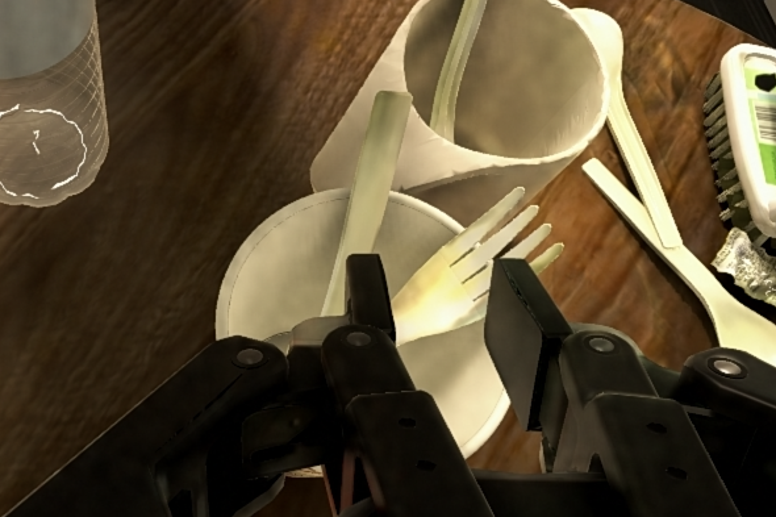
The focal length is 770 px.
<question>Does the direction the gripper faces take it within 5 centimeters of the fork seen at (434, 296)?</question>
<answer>yes</answer>
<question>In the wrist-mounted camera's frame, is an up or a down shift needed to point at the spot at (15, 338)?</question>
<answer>down</answer>
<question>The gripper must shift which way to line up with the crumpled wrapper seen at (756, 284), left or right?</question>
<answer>right</answer>
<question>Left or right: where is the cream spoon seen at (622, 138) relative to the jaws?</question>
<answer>right</answer>
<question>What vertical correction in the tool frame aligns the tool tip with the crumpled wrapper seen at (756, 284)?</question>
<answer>8.4 centimeters down</answer>
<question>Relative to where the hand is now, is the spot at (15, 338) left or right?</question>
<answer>left</answer>
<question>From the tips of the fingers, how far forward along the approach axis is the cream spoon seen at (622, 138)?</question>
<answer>approx. 23.5 centimeters</answer>
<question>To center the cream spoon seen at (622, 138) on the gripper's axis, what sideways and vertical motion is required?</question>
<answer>13.7 centimeters to the right; 2.7 centimeters down</answer>
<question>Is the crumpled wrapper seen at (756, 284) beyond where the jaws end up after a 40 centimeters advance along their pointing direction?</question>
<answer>no</answer>
